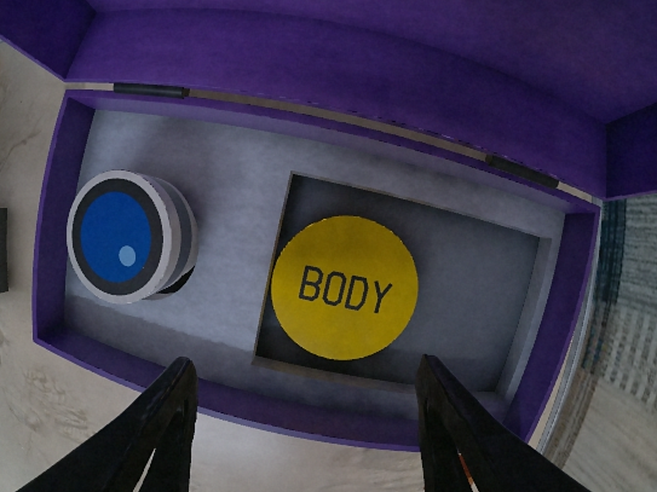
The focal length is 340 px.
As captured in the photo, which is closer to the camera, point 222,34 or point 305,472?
point 222,34

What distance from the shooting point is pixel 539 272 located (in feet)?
0.510

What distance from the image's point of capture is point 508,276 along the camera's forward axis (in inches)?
6.37

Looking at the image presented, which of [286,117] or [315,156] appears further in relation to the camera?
[315,156]

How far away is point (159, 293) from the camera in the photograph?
16.1cm

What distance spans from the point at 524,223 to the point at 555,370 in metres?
0.075

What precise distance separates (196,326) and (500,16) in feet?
0.586

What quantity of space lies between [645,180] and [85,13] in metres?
0.258

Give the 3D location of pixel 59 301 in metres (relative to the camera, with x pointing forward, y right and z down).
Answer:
(0.140, -0.146, 0.031)

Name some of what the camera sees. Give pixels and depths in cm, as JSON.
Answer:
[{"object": "lens", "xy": [149, 220], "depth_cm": 11.3}, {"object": "body cap", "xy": [357, 261], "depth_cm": 14.1}]

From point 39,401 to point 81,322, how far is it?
0.143 m

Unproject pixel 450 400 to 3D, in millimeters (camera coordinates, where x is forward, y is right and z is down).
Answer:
(74, 31, 39)

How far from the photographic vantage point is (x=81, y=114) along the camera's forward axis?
0.127m

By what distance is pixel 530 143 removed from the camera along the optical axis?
11.6 cm

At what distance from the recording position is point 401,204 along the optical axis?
0.157 meters

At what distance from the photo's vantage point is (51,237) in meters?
0.127

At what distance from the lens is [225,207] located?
143 mm
